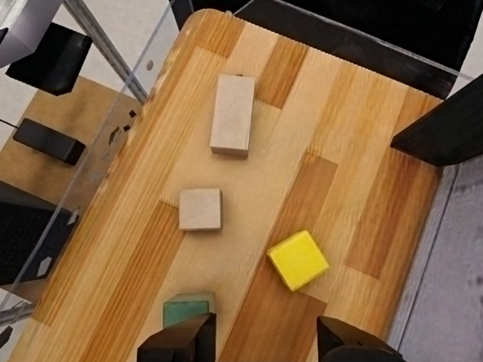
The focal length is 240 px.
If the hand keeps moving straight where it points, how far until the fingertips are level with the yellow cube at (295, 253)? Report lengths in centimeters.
2.8 cm
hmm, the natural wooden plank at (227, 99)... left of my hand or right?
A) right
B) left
B)
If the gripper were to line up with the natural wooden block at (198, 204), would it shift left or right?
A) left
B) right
A)
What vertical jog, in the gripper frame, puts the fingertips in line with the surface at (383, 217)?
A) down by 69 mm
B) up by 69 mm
B)
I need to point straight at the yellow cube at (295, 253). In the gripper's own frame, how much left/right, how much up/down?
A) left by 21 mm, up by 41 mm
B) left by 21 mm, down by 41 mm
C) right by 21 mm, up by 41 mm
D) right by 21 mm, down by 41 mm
C)
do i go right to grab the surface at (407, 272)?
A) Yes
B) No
A)
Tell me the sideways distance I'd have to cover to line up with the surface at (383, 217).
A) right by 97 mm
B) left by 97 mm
A)
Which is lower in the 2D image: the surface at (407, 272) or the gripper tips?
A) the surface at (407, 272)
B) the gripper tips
B)
